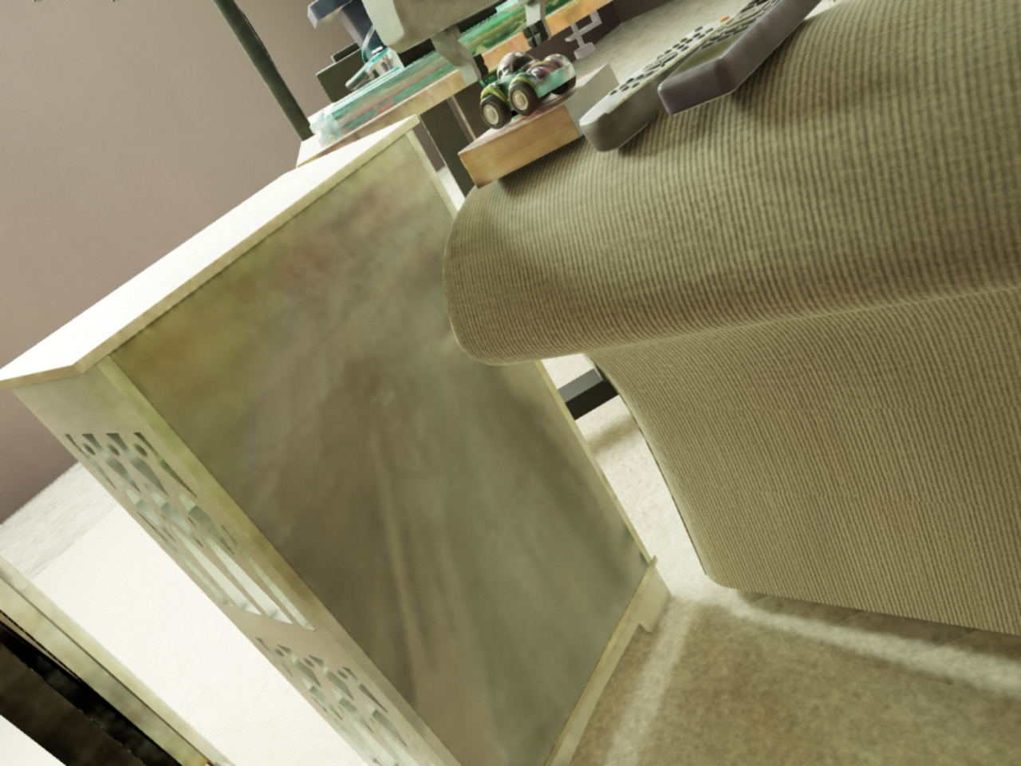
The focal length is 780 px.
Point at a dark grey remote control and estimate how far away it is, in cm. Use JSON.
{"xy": [731, 69], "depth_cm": 47.6}
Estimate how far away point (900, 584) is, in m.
0.857
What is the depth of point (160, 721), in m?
1.199
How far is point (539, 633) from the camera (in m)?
0.900
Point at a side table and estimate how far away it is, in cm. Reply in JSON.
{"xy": [371, 450], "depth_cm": 74.0}
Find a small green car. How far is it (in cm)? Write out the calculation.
Location: (534, 80)
Opposite edges: (480, 108), (563, 56)
Size in pixels = √((563 − 480)² + (108 − 56)²) = 98 px
Physical size ≈ 8.4 cm
Depth = focal length × physical size / size in pixels = 780 × 8.4 / 98 = 66.9 cm
